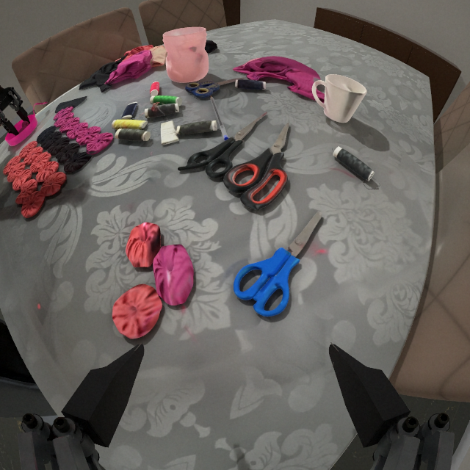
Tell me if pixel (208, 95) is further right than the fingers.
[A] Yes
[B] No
[B] No
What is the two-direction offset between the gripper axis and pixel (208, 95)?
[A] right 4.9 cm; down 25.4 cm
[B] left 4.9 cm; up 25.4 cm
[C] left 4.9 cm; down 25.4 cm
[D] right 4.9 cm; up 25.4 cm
[B] left 4.9 cm; up 25.4 cm
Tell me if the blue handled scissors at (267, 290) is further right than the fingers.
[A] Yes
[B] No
[A] Yes
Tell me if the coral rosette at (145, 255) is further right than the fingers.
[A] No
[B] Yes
[A] No
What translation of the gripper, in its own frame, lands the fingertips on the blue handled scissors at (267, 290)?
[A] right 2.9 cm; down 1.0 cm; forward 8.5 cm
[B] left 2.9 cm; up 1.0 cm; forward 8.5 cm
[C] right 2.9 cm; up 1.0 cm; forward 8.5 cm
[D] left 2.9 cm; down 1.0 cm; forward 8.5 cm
[A] right 2.9 cm; down 1.0 cm; forward 8.5 cm
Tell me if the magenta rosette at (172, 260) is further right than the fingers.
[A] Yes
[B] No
[B] No
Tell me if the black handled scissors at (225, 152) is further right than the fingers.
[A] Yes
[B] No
[B] No
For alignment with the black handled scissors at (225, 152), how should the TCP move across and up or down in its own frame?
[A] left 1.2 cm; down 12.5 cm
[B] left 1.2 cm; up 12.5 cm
[B] left 1.2 cm; up 12.5 cm
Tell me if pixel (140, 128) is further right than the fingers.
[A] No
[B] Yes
[A] No
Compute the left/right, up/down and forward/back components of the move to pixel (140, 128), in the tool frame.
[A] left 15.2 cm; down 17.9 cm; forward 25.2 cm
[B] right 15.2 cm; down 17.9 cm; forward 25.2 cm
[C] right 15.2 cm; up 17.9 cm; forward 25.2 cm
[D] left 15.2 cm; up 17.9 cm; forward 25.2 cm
[D] left 15.2 cm; up 17.9 cm; forward 25.2 cm
